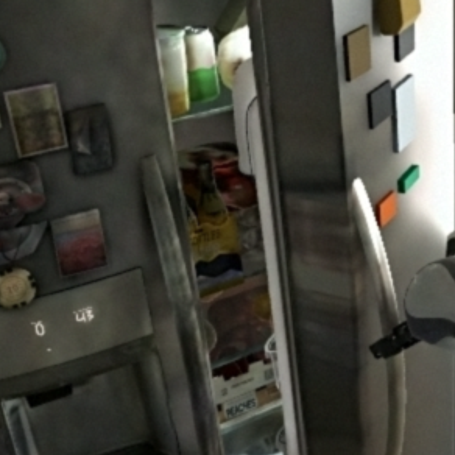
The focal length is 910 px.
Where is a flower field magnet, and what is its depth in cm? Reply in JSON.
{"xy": [83, 226], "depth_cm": 125.1}
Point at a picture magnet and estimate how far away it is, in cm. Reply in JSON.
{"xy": [39, 128], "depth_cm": 117.0}
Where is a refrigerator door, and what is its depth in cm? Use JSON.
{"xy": [126, 440], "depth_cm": 153.4}
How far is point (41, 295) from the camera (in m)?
1.270
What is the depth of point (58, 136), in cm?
118.5
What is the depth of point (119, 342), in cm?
135.6
